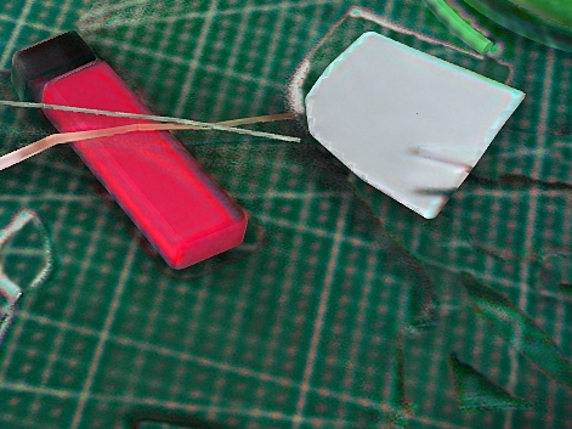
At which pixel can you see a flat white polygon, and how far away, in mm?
(402, 96), 520 mm

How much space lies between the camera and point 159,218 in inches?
18.23

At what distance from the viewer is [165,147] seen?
0.479m

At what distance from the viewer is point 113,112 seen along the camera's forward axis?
0.480 m

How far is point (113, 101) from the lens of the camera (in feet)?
1.599

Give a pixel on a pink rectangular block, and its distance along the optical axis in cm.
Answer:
[143,163], 47.4 cm

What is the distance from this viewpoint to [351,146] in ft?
1.646

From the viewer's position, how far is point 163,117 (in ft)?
1.580

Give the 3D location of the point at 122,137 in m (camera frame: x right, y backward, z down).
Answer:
(-0.043, -0.479, -0.020)

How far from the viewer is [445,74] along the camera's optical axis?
529 mm

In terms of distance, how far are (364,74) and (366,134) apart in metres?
0.025

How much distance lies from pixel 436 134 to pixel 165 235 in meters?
0.092

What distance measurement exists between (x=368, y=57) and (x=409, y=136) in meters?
0.033

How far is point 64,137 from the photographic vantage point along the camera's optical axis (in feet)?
1.551

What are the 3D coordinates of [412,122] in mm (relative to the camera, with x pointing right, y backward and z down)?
(35, -513, -26)
